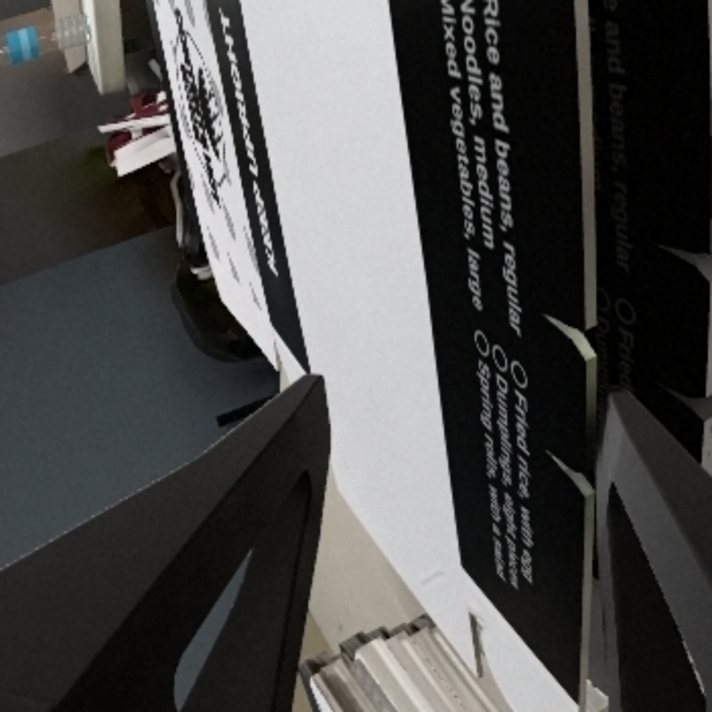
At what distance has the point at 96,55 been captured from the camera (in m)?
1.24

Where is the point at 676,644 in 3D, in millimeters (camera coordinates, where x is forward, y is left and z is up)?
(91, -41, -39)

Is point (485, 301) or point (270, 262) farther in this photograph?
point (270, 262)

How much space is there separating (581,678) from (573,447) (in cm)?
6.1

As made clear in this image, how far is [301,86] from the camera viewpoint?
0.18 meters

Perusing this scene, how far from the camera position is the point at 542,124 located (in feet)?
0.30

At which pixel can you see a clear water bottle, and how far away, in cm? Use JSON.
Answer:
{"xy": [76, 27], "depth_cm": 119.9}

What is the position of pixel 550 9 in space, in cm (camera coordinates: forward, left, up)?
(8.2, -2.2, 4.1)

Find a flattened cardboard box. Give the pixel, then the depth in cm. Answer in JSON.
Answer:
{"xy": [323, 696], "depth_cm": 33.8}

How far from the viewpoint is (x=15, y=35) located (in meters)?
1.16

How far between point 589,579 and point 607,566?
29mm

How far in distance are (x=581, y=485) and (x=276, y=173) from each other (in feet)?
0.48

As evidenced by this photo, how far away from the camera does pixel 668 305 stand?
11.5 centimetres

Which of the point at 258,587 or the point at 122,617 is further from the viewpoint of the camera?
the point at 258,587

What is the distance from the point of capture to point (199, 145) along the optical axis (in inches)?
13.27

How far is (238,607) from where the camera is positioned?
0.10 meters

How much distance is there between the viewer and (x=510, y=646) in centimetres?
17.8

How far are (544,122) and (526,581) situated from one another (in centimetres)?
9.8

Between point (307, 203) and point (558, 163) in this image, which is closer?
point (558, 163)
